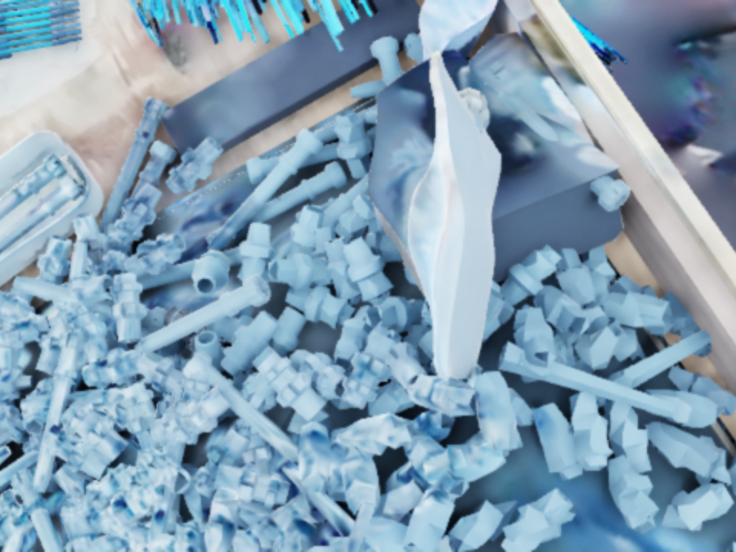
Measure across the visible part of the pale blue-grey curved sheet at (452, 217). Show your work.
Real size ≈ 15.3 cm
Edge pixels: (441, 378), (461, 96)
Apparent size = √((461 − 441)² + (378 − 96)²) = 283 px
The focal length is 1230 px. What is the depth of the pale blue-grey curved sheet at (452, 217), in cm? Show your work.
Depth = focal length × real size / apparent size = 1230 × 15.3 / 283 = 66.5 cm
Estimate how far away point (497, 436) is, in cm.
65.1
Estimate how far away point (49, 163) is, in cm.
83.2
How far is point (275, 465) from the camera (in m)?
0.720
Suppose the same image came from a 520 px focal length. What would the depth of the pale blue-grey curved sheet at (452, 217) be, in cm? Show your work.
Depth = focal length × real size / apparent size = 520 × 15.3 / 283 = 28.1 cm
